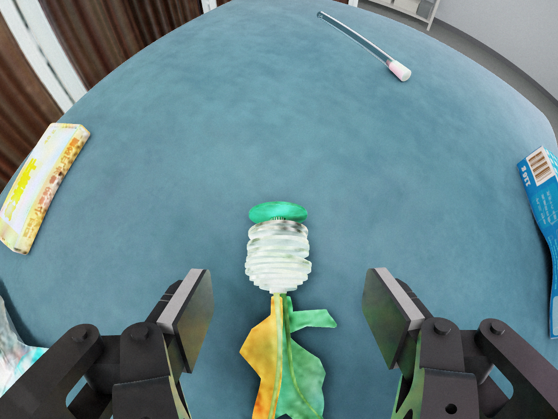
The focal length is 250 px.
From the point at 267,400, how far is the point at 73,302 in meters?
0.16

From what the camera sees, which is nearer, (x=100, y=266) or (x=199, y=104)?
(x=100, y=266)

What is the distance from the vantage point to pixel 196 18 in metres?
0.34

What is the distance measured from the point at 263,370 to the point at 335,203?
0.408 feet

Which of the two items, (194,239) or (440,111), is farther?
(440,111)

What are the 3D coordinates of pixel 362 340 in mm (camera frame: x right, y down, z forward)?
(54, 85, 143)

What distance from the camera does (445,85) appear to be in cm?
26.8

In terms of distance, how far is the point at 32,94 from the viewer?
0.740ft

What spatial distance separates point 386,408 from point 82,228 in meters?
0.27

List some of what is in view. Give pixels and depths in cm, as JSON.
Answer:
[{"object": "yellow snack packet", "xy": [30, 183], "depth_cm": 17.2}, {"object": "clear tube", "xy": [353, 34], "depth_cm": 28.7}]

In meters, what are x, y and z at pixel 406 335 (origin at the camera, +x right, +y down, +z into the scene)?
(0.038, 0.038, 0.063)

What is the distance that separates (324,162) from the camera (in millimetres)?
202

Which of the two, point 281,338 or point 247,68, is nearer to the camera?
point 281,338

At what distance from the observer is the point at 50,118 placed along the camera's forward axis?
0.28m

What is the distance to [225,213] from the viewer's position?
0.597 feet

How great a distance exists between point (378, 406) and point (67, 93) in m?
0.54

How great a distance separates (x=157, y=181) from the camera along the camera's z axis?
0.19 metres

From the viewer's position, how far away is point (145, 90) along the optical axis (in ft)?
0.82
